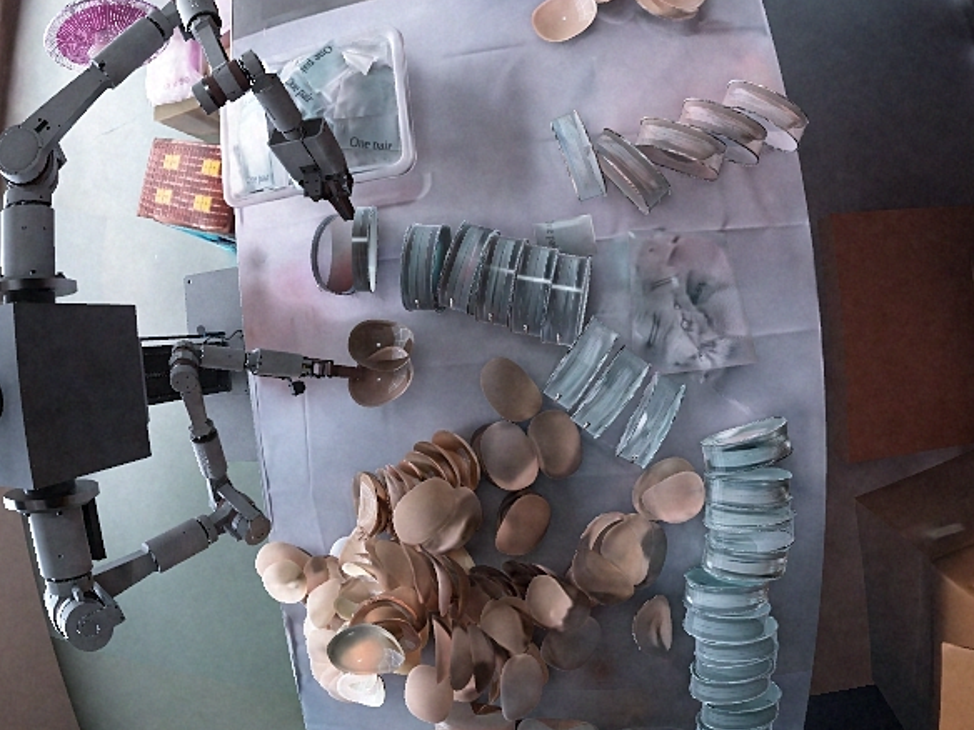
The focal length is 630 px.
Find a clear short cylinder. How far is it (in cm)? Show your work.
Location: (569, 309)
Edge pixels: (558, 344), (572, 255)
Size in the image = √((572 - 558)² + (344 - 255)²) = 90 px
True size ≈ 15.5 cm
Depth = focal length · true size / size in the image = 630 · 15.5 / 90 = 108.5 cm
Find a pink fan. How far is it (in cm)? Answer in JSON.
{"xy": [84, 32], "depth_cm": 128.0}
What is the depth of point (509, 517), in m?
1.106
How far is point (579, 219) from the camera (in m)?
1.120
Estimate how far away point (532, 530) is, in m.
1.102
